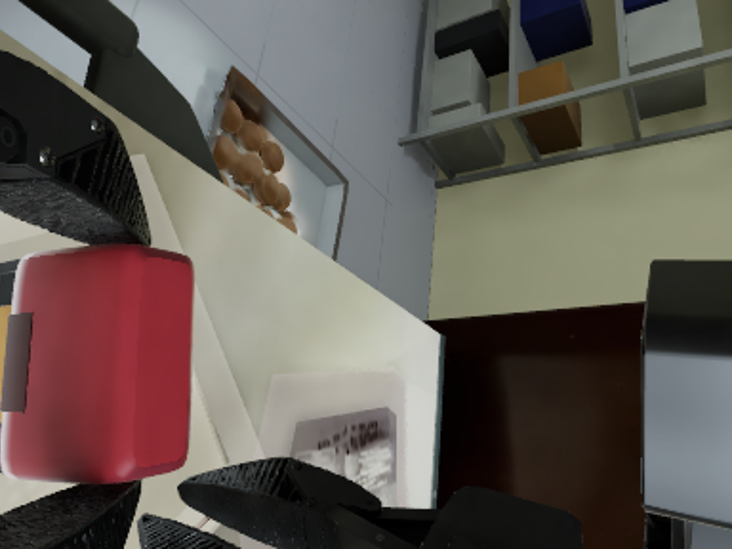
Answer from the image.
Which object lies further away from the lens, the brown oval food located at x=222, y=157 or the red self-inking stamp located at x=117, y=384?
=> The brown oval food.
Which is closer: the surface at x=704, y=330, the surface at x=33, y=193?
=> The surface at x=704, y=330.
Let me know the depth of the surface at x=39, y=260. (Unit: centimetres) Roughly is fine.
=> Approx. 17 centimeters.
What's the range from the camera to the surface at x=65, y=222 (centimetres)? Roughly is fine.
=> Approx. 15 centimeters.
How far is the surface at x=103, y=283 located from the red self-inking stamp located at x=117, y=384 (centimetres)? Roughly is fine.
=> Approx. 3 centimeters.
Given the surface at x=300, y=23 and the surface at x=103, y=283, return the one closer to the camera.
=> The surface at x=103, y=283.
